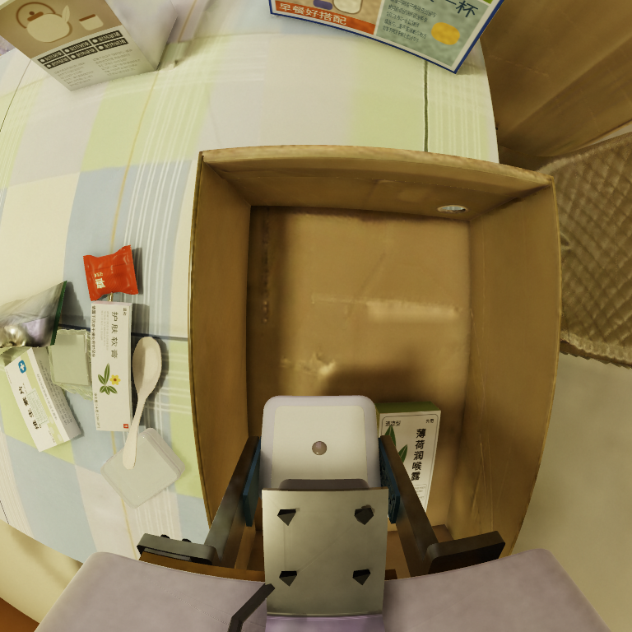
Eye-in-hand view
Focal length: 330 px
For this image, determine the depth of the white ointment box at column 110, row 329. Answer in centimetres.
25
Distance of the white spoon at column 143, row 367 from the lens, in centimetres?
29
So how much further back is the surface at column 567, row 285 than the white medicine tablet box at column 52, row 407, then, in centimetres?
28
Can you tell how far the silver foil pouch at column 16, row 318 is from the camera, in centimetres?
23
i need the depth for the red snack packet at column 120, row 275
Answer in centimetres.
27
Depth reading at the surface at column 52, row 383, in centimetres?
28
